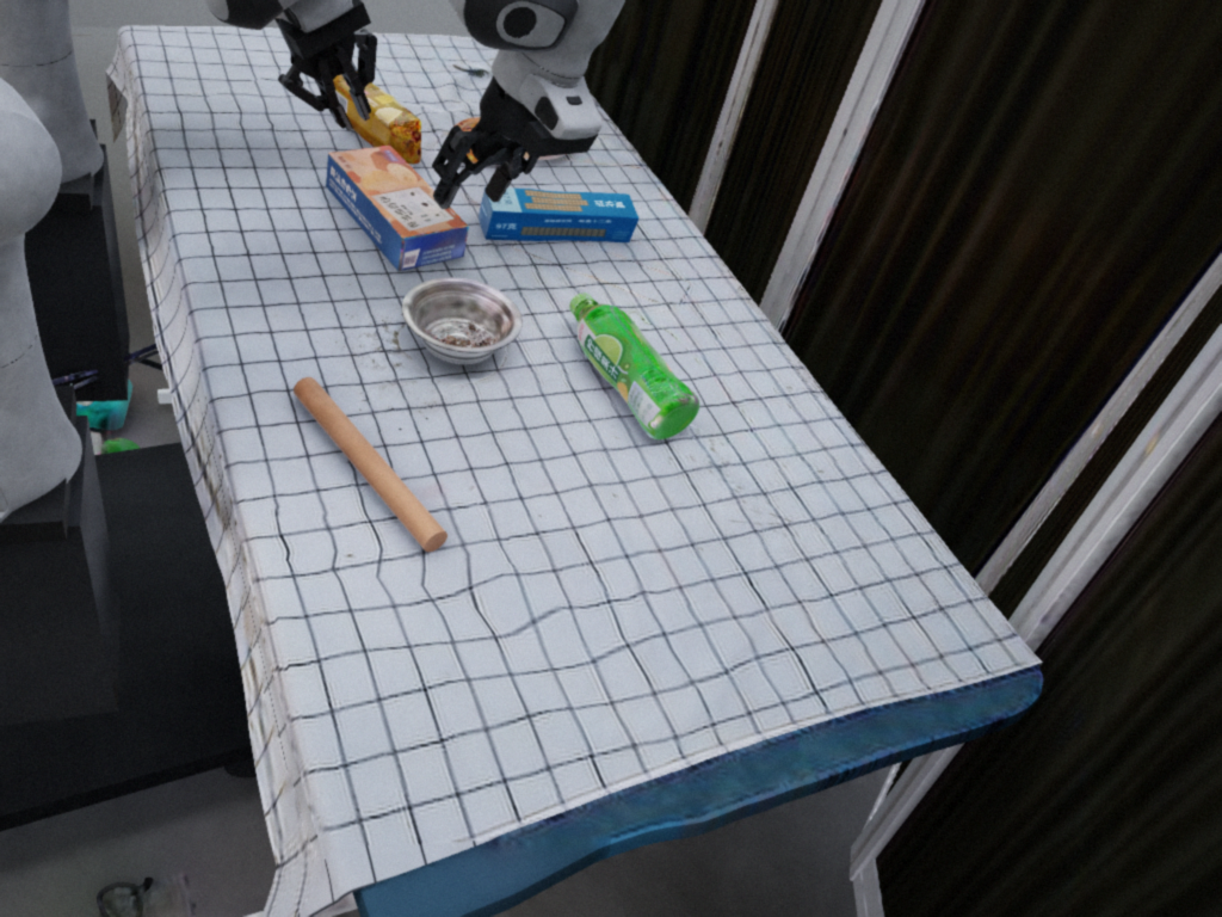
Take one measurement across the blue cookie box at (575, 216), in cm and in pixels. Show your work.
Actual span ~ 21.3 cm
Edge pixels: (478, 212), (638, 219)
Apparent span = sqrt((638 - 478)**2 + (219 - 212)**2) = 160 px
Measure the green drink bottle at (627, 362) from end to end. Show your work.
Actual span ~ 18.8 cm
Edge pixels: (582, 309), (683, 428)
Apparent span = sqrt((683 - 582)**2 + (428 - 309)**2) = 156 px
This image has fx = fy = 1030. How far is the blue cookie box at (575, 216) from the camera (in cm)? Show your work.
Depth = focal length * actual span / apparent span = 1030 * 21.3 / 160 = 137.1 cm
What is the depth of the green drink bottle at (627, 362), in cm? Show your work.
Depth = focal length * actual span / apparent span = 1030 * 18.8 / 156 = 124.1 cm
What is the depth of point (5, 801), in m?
1.206
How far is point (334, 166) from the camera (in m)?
1.310
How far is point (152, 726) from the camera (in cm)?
130.9
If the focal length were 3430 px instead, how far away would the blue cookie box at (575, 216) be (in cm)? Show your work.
Depth = focal length * actual span / apparent span = 3430 * 21.3 / 160 = 456.6 cm
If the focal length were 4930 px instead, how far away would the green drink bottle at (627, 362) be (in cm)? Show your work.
Depth = focal length * actual span / apparent span = 4930 * 18.8 / 156 = 594.1 cm
